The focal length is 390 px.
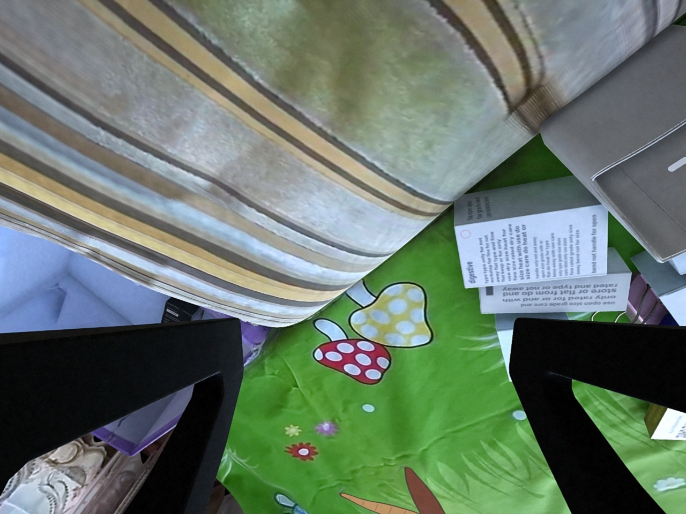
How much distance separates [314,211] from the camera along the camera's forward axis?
0.568ft

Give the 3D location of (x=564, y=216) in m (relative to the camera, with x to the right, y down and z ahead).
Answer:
(0.101, -0.019, 0.178)

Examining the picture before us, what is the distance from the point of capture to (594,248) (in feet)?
0.598

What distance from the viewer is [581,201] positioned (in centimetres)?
17.8

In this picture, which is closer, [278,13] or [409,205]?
[278,13]

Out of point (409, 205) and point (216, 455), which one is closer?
point (216, 455)

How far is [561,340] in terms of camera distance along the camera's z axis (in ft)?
0.228

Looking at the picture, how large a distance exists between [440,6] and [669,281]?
0.172 meters

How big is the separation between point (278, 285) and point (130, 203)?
0.281ft

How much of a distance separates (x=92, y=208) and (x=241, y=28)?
102 millimetres

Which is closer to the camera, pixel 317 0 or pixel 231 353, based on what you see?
pixel 231 353

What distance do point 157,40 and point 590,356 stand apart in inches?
5.68

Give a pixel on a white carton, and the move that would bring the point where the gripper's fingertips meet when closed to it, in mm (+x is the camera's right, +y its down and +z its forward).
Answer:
[536, 227], offset (83, -34, 94)

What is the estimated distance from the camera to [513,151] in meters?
0.190

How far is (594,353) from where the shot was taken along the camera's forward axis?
0.061 m

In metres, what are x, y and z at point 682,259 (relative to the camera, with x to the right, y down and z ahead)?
(0.158, 0.001, 0.181)

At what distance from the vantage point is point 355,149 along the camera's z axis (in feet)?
0.495

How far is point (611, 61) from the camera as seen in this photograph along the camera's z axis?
0.503 feet
